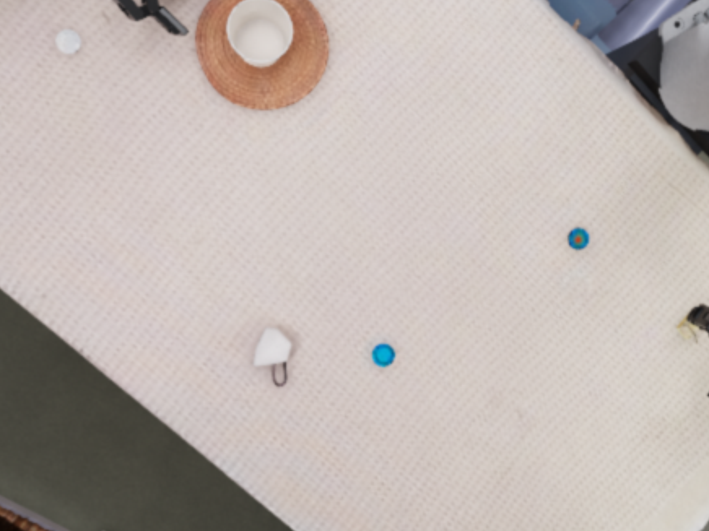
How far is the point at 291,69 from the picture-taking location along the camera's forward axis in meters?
1.036

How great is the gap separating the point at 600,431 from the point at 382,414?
29.4 cm

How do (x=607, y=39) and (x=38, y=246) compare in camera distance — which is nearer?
(x=38, y=246)

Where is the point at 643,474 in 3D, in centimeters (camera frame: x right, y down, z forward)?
(39.0, 28.2, 111.5)

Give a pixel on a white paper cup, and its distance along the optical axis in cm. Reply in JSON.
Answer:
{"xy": [256, 44], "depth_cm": 102.5}

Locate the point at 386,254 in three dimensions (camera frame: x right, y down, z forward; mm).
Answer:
(42, -14, 1065)

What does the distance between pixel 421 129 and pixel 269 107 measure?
191 millimetres

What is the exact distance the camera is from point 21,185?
1.016 m

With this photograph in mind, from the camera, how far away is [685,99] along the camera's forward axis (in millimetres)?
1041

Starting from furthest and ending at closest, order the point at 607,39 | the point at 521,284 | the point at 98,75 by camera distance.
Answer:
the point at 607,39 > the point at 521,284 > the point at 98,75

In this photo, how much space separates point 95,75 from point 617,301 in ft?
2.333

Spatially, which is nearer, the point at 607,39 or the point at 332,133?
the point at 332,133

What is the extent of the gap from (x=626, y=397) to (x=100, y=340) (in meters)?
0.677

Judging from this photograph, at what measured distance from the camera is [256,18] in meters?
1.021

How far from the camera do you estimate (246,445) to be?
1.057 m

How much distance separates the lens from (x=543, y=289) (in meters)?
1.089

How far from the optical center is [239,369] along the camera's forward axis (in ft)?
3.451

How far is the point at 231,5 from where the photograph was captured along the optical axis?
1.026 metres
